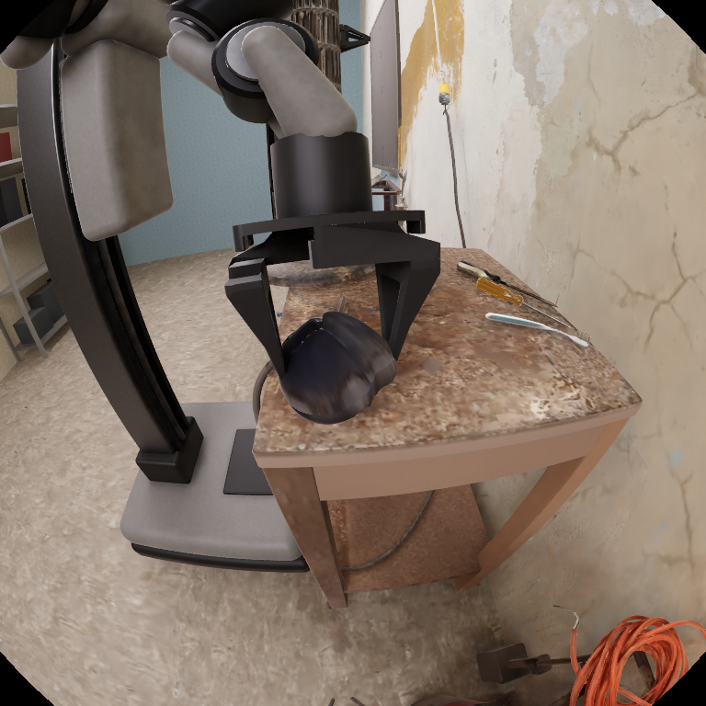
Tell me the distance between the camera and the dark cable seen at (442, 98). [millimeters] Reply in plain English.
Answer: Around 558 millimetres.
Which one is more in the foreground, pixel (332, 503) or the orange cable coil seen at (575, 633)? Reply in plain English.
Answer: That would be the orange cable coil seen at (575, 633).
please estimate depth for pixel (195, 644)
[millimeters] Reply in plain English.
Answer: I'd estimate 467 millimetres.
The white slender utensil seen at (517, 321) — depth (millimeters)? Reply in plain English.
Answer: Estimated at 316 millimetres.
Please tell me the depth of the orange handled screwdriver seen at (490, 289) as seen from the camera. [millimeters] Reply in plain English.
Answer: 372 millimetres, roughly.
